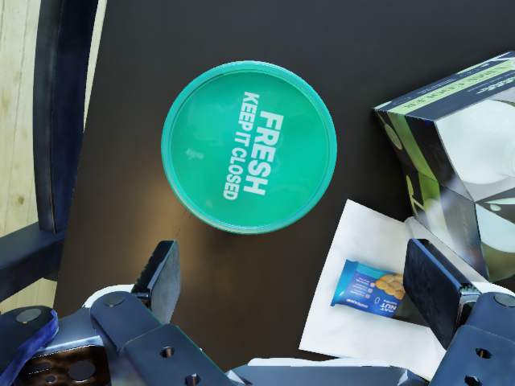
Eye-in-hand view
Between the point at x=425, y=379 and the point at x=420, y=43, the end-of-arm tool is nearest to the point at x=420, y=43.
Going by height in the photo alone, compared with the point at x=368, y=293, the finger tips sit higher.
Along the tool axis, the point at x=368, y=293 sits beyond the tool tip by 0.15 m.
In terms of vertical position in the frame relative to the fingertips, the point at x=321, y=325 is further down.
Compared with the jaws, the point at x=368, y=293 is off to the right.
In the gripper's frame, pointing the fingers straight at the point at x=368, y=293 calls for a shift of 0.09 m to the right and 0.12 m down.
